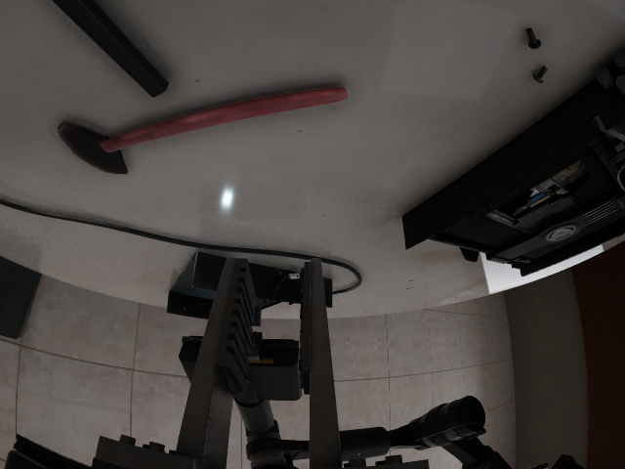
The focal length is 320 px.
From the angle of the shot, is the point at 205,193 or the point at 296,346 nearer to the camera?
the point at 205,193

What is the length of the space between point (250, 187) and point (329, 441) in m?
0.177

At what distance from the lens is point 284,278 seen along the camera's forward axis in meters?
0.367

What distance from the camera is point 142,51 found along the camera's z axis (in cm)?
10.8

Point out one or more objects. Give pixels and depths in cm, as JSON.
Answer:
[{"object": "black handled knife", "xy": [125, 60], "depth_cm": 10.3}, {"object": "black power cord", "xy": [100, 225], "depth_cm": 25.4}]

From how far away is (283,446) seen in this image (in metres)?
0.417

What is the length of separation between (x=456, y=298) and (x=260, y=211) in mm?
456

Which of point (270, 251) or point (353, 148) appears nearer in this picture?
point (353, 148)

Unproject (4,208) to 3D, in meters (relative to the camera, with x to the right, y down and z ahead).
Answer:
(-0.330, -0.028, 0.225)

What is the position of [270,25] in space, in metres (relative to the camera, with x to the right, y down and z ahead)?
(-0.016, -0.081, 0.105)

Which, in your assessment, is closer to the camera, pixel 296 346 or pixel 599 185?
pixel 599 185

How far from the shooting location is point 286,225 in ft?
0.875

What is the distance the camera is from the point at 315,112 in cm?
15.0

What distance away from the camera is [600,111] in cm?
10.1

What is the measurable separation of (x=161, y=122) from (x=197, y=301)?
42.9 cm

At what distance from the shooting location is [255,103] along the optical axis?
5.33 inches

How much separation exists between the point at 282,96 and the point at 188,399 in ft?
0.406

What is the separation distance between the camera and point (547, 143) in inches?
5.21
